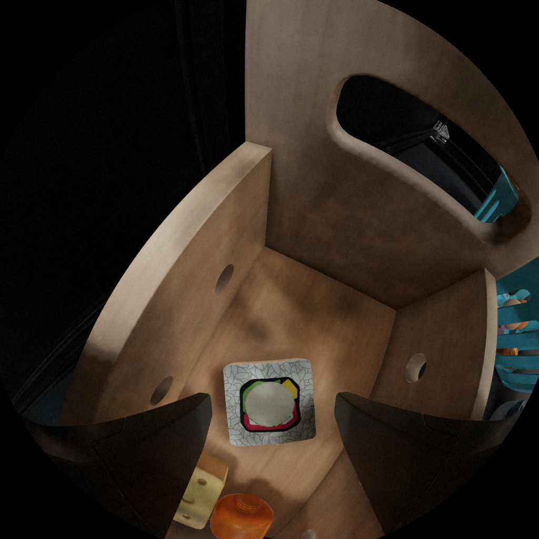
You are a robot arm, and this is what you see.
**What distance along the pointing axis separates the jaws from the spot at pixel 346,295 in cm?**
4.6

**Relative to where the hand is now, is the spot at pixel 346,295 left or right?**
right

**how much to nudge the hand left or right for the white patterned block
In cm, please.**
right by 0.5

